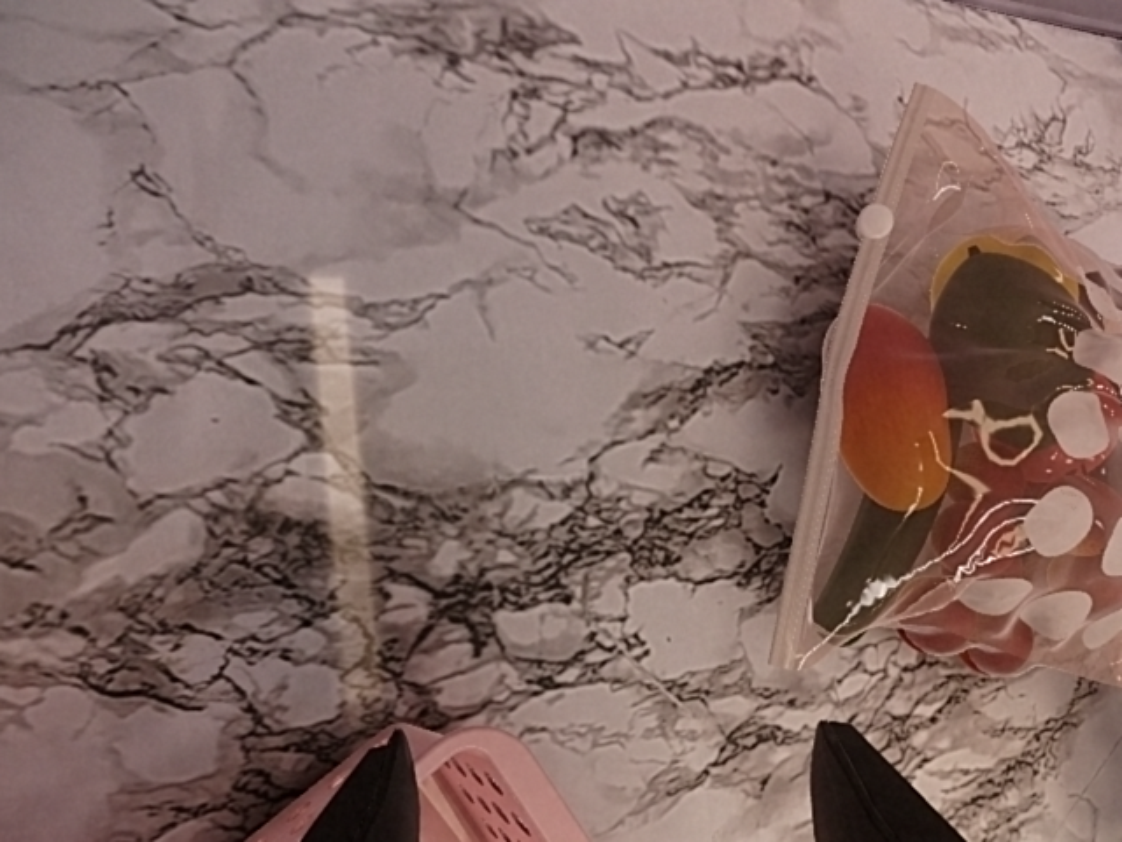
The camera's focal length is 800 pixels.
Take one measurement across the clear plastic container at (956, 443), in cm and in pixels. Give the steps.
Physical size ≈ 23.8 cm
Endpoints: (945, 656), (974, 119)
Apparent size = sqrt((974 - 945)^2 + (656 - 119)^2) = 538 px
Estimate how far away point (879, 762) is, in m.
0.084
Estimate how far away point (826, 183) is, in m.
0.426
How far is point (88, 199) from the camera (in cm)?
28.2
